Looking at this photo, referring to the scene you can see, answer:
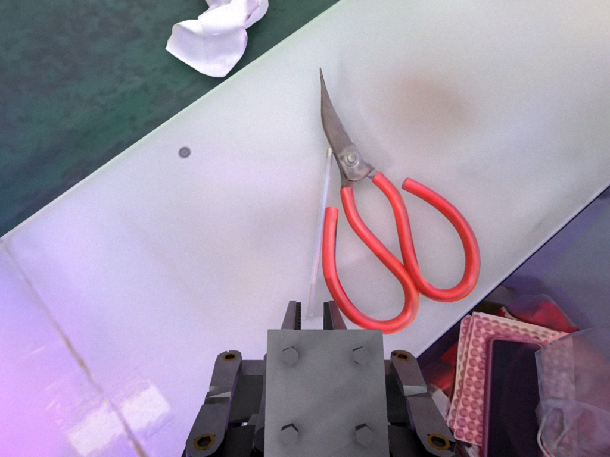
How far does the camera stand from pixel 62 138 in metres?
0.294

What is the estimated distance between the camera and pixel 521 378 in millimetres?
462

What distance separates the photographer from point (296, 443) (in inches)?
2.79

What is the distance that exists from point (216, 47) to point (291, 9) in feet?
0.275

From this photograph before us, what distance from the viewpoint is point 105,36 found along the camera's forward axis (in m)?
0.312

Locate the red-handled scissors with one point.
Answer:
(358, 171)

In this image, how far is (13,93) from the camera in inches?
11.86

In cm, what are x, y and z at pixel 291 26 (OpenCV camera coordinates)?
(-1.3, -19.6, 31.6)

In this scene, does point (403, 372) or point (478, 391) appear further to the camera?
point (478, 391)

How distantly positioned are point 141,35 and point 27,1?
11.9cm

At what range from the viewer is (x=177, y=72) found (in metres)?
0.306

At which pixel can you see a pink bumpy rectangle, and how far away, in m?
(473, 392), 0.468 m

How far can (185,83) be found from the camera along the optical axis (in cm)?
30.5

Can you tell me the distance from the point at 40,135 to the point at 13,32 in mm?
112

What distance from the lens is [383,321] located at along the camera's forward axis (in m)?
0.216

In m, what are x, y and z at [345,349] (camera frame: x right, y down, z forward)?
(0.009, 0.028, 0.076)

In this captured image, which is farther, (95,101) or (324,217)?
(95,101)

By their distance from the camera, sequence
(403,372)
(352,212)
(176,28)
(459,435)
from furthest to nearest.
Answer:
1. (459,435)
2. (176,28)
3. (352,212)
4. (403,372)

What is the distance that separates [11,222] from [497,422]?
61.3 centimetres

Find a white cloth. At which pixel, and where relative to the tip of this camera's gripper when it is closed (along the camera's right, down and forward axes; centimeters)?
(217, 46), offset (-8.5, -22.6, 9.5)

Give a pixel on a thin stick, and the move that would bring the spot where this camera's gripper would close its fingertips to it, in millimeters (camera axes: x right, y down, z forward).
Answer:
(324, 204), offset (9, -74, 24)
